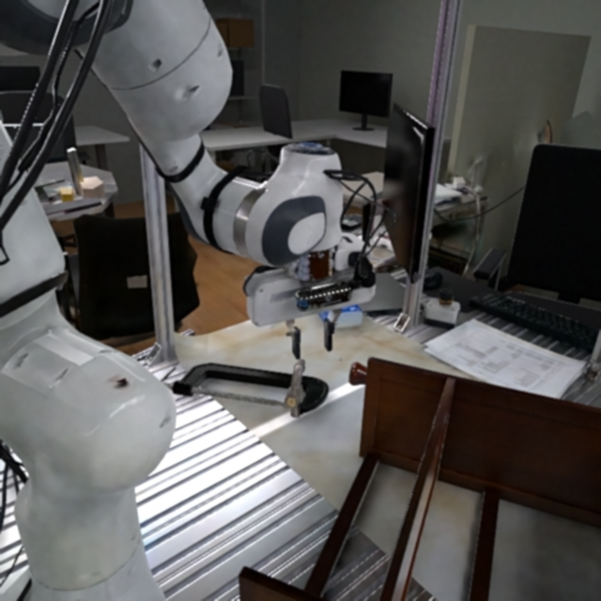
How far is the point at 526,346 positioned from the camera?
1248mm

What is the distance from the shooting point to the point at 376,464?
863mm

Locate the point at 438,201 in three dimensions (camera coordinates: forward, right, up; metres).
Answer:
(2.270, 0.596, 0.429)

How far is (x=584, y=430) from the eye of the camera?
0.725 metres

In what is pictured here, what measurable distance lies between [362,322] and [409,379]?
552 mm

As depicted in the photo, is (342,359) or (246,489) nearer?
(246,489)

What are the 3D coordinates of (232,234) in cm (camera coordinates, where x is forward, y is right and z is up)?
(64.1, -8.3, 8.1)

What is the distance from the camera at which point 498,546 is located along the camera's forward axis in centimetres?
74.5

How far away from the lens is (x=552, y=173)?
1.923m

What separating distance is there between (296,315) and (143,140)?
1.129 ft

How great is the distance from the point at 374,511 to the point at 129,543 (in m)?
0.398

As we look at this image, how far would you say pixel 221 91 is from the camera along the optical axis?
46.6 centimetres

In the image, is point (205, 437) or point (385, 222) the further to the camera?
point (385, 222)

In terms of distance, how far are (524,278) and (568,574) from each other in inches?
61.98

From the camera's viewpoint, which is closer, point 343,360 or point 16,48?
point 16,48

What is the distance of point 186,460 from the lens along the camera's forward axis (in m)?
0.893

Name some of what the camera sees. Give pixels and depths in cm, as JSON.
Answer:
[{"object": "black keyboard", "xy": [509, 311], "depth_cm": 137.0}, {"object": "printed paper sheets", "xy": [535, 373], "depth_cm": 114.5}, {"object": "stop switch", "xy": [435, 316], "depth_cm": 132.6}]

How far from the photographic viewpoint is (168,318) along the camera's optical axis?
1123mm
